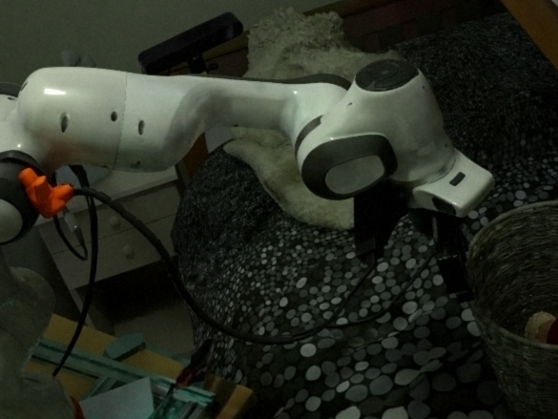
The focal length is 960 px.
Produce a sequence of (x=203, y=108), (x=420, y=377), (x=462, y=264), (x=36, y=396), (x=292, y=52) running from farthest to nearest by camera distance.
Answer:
(x=292, y=52), (x=420, y=377), (x=36, y=396), (x=462, y=264), (x=203, y=108)

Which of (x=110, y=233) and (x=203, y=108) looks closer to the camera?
(x=203, y=108)

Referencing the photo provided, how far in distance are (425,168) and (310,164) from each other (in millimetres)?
138

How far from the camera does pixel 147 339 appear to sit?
9.407ft

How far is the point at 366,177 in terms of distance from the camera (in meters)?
1.106

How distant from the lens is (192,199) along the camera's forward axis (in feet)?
7.374

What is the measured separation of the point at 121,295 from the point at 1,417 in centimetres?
173.1

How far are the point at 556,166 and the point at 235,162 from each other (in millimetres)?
709

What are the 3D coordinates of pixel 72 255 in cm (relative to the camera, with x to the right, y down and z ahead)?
(-54.2, 12.0, 251.0)

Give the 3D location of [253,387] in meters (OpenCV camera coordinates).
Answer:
(-0.047, 0.323, 1.736)

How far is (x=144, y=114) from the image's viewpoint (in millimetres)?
1034

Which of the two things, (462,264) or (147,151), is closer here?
(147,151)

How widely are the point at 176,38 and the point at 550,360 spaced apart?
73.5cm

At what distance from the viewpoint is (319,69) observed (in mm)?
2156

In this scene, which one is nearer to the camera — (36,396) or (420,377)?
(36,396)

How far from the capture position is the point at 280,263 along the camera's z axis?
191.7cm

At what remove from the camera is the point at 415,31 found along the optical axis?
95.82 inches

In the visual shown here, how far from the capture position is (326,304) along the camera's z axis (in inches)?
71.07

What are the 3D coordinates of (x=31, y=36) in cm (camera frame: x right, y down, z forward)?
(-64.1, -44.6, 250.3)

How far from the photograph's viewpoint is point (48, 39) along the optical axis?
251.5 cm

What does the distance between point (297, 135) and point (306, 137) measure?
0.030 m

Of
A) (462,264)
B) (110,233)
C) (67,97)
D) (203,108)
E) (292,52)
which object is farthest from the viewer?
(110,233)

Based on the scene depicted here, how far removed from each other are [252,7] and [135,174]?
21.29 inches
